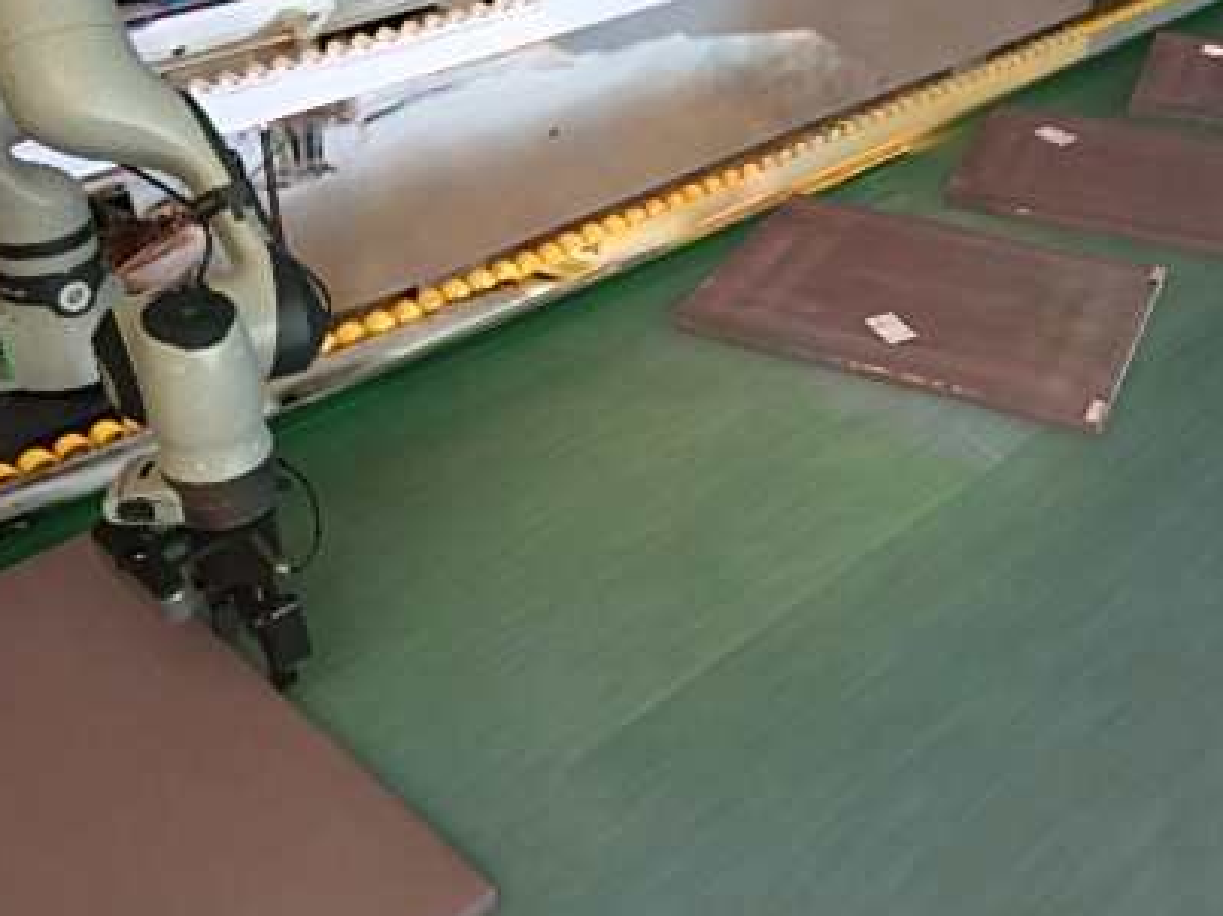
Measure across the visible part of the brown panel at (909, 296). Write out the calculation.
True size ≈ 52.9 cm
Edges: (732, 252), (1131, 352)
Apparent size = √((1131 − 732)² + (352 − 252)²) = 411 px
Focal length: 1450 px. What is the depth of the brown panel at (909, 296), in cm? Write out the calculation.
Depth = focal length × true size / apparent size = 1450 × 52.9 / 411 = 186.6 cm
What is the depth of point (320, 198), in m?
2.970
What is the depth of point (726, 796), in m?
1.167
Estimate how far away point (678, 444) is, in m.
1.584
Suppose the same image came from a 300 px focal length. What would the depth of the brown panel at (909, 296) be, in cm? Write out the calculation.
Depth = focal length × true size / apparent size = 300 × 52.9 / 411 = 38.6 cm
